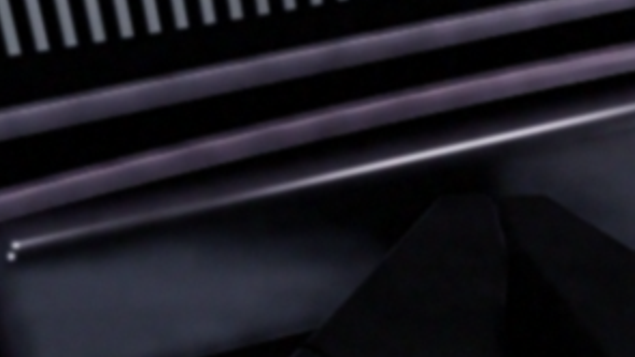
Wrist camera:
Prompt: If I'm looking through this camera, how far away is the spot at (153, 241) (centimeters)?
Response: roughly 10.8 cm

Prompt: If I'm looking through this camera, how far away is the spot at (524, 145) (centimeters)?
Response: roughly 11.2 cm

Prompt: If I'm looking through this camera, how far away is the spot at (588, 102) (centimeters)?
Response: roughly 11.3 cm

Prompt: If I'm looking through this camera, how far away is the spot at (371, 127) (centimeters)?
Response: roughly 11.1 cm

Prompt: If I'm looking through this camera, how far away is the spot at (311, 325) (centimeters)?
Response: roughly 11.6 cm

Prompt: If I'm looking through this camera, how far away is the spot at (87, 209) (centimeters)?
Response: roughly 10.7 cm

